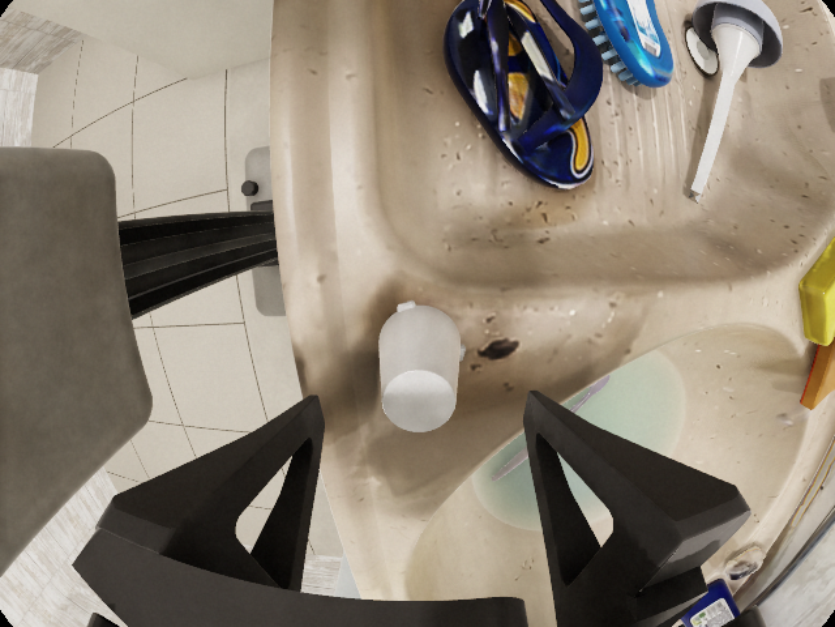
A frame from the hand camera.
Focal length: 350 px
> I want to know how far the blue scrubbing brush is from the camera. Round it.
0.15 meters
> need width of the small cylinder
Round it.
0.03 meters
> Identify the one closer to the camera: the small cylinder or the navy sandal.
the small cylinder
